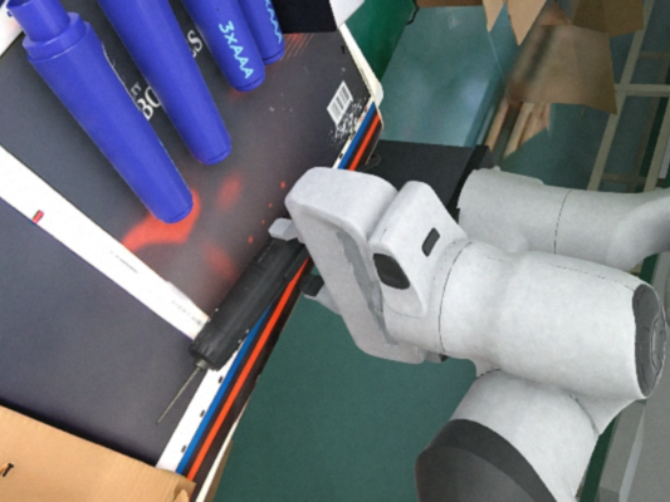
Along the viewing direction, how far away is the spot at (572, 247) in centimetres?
83.5 centimetres

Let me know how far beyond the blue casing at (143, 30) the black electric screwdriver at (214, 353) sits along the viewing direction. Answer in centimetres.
10.7 centimetres

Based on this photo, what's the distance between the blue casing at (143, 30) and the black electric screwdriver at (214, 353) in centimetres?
24.7 centimetres

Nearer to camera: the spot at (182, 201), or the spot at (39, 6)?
The spot at (39, 6)

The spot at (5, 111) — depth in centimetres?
37.1 centimetres

